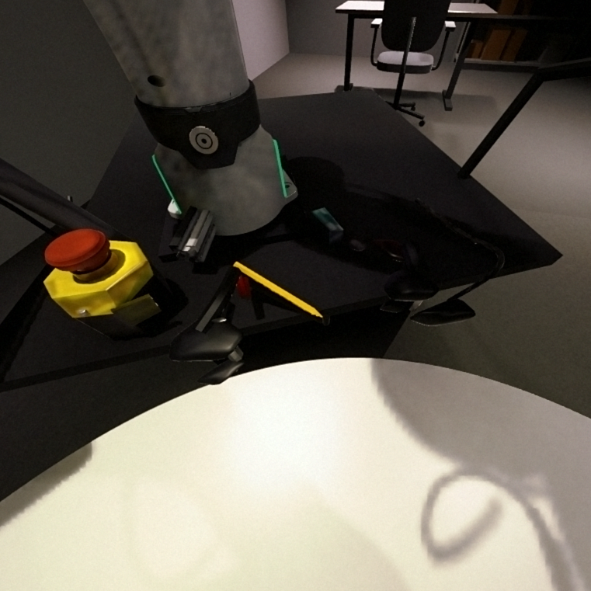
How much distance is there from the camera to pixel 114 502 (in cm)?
25.5

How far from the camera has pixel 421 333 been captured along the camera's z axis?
103.2cm

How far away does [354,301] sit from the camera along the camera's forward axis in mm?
272

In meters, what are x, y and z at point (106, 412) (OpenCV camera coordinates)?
(-0.688, 0.430, 1.027)

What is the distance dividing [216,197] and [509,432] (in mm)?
415

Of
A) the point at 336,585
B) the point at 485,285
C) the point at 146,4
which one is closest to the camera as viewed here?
the point at 146,4

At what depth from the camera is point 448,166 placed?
40.5 centimetres

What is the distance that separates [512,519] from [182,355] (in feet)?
1.048

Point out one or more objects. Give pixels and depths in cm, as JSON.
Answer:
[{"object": "emergency stop button", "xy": [85, 283], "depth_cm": 22.7}, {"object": "box", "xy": [329, 230], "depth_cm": 30.1}, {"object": "yellow rod", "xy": [283, 293], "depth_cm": 25.7}]

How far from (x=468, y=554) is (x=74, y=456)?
1.239ft

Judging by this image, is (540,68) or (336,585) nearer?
(336,585)

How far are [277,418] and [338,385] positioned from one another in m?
0.076

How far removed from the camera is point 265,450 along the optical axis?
0.258 metres

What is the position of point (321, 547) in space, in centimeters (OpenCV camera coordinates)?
(2.6, 21.1, 21.5)

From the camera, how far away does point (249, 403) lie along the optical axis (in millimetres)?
284

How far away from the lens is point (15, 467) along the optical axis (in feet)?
3.182

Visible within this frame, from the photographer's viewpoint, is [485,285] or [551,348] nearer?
[551,348]

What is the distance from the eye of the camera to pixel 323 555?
0.696 ft
